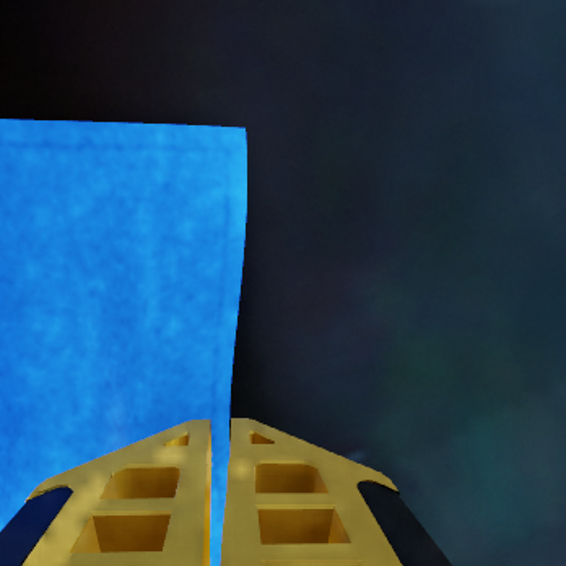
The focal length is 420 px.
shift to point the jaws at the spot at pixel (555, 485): right 89 mm, down 27 mm
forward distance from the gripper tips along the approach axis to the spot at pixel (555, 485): 5 mm
